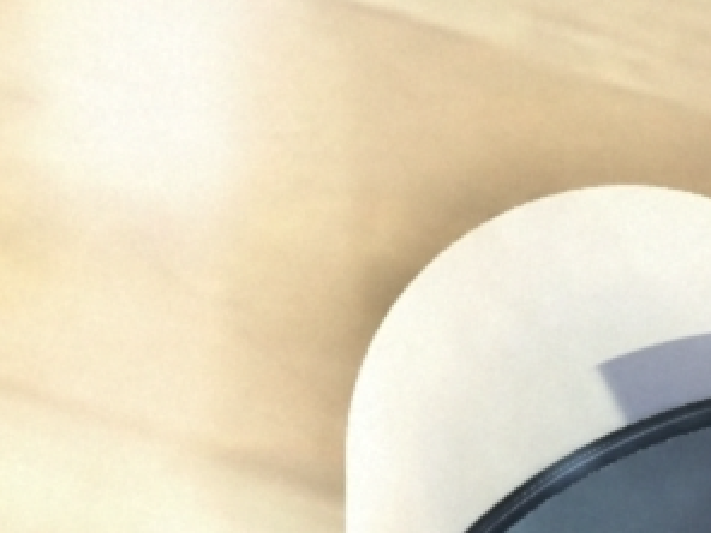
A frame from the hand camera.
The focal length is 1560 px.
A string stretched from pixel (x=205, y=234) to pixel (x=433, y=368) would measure 3.4 in.
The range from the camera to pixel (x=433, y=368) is 6.6 in.
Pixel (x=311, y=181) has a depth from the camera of 9.6 in.
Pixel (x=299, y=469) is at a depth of 10.0 in.
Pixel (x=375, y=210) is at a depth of 9.6 in.
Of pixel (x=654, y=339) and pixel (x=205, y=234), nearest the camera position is pixel (x=654, y=339).
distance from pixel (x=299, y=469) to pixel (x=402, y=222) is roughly 1.7 in
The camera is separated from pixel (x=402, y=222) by 9.7 in.
